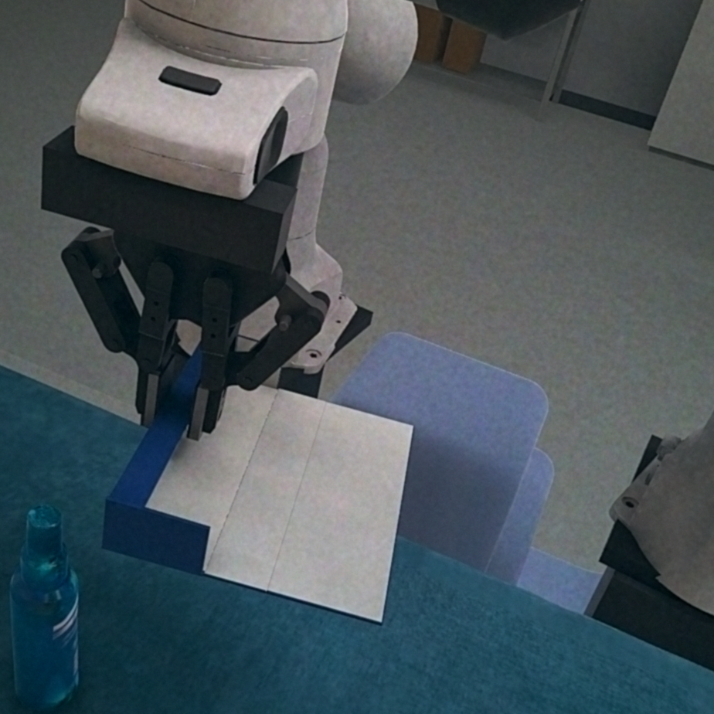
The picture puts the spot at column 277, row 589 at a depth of 41.4 centimetres.
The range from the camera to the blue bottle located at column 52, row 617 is 48.6 centimetres.
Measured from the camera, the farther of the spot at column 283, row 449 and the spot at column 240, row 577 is the spot at column 283, row 449.
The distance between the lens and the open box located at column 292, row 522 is 45.2 centimetres.
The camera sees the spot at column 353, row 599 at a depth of 41.9 centimetres.
